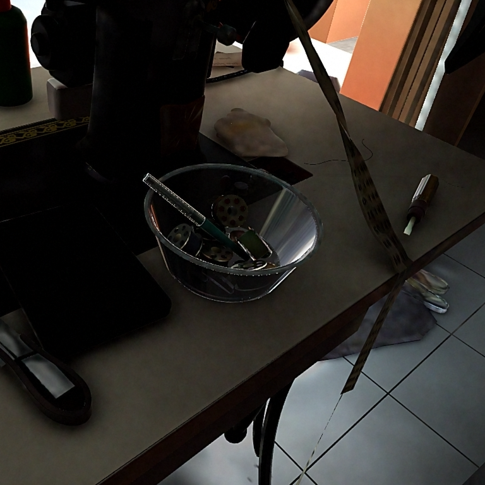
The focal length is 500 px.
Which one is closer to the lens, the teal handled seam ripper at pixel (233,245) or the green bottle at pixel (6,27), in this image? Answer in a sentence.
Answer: Between the green bottle at pixel (6,27) and the teal handled seam ripper at pixel (233,245), the nearer to the camera turns out to be the teal handled seam ripper.
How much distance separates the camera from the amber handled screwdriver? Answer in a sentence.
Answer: The camera's distance to the amber handled screwdriver comes out to 354 mm.
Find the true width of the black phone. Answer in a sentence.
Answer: To grasp the black phone, the gripper must open about 71 mm.
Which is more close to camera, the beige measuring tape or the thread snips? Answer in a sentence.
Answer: Comparing how far the beige measuring tape and the thread snips are from the camera, the nearer is the thread snips.
